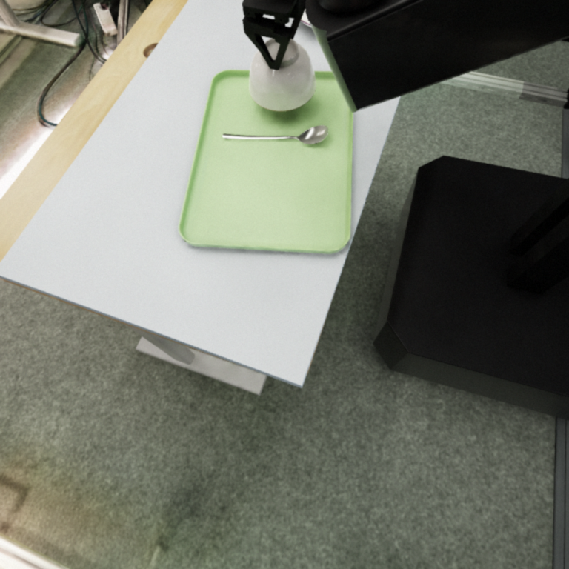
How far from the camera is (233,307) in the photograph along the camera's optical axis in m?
0.543

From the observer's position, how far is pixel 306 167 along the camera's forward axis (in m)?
0.634

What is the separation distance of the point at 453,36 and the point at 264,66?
421 millimetres

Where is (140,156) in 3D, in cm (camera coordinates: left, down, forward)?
(25.0, -22.2, 66.2)

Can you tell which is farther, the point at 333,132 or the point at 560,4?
the point at 333,132

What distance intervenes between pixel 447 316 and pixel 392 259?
11.96 inches

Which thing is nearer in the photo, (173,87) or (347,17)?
(347,17)

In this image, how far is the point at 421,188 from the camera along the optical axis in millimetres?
1066

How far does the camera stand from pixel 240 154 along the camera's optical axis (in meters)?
0.651

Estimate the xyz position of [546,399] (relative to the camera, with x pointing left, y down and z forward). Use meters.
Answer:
(-0.617, 0.271, 0.898)

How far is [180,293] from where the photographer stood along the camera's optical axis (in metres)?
0.556

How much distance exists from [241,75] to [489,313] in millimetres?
761

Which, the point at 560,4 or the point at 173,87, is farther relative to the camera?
the point at 173,87

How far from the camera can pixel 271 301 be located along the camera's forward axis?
0.543 m

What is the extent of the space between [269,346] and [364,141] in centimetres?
38.8

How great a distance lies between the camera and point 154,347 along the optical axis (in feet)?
3.766

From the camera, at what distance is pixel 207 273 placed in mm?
567
